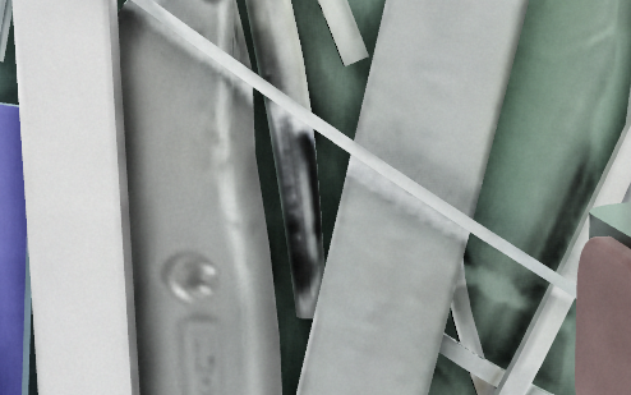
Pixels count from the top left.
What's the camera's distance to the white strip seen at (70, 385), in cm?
The camera sees the white strip seen at (70, 385) at a depth of 21.7 centimetres.

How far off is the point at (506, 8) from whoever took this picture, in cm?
Relative to the camera, the point at (506, 8) sits at a depth of 21.5 centimetres.

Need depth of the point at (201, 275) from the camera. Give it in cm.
From the lens, the point at (201, 275) is about 21.7 centimetres away.

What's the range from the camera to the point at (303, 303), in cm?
Looking through the camera, the point at (303, 303) is about 22.8 centimetres away.

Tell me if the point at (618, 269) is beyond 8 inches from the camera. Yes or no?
no

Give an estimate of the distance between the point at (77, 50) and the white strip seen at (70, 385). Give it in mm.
From the point at (77, 50) to the white strip seen at (70, 385) it is 79 millimetres.

